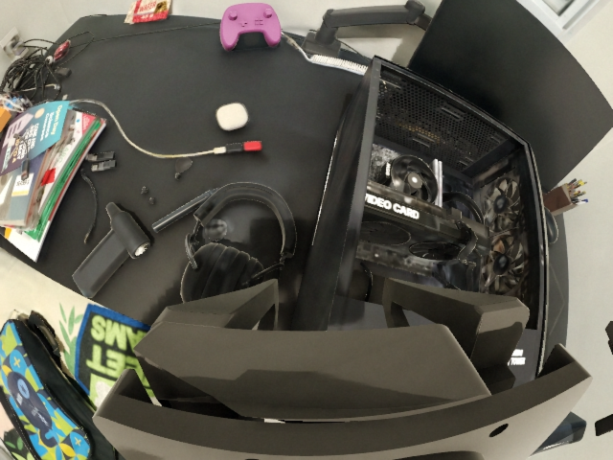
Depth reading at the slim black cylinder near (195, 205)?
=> 16.0 in
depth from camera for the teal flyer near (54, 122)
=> 12.6 in
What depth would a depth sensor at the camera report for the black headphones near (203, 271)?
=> 12.2 in
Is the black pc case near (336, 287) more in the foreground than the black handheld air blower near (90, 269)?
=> yes
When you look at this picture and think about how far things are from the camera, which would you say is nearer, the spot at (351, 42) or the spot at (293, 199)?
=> the spot at (293, 199)
